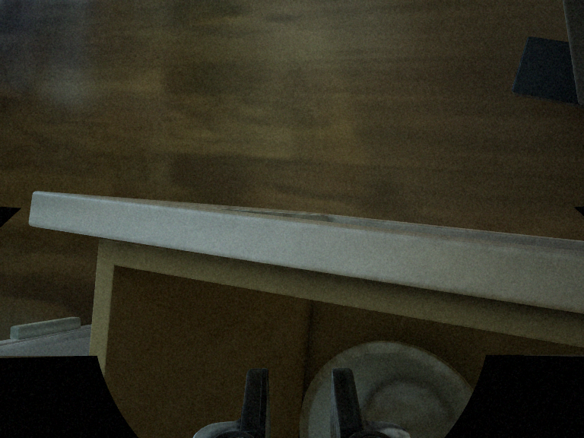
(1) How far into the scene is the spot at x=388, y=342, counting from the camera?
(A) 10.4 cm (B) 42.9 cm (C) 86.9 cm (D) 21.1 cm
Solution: (B)
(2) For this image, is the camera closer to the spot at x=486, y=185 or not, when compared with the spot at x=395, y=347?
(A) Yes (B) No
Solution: (B)
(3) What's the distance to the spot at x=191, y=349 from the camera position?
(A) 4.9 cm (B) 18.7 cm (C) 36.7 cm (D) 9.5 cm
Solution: (C)
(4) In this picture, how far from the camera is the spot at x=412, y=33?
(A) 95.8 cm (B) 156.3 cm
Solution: (A)
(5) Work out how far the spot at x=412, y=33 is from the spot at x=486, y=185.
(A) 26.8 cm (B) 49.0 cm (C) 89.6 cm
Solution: (A)
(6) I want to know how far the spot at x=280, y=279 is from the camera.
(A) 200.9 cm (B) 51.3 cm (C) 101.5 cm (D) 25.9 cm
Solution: (D)
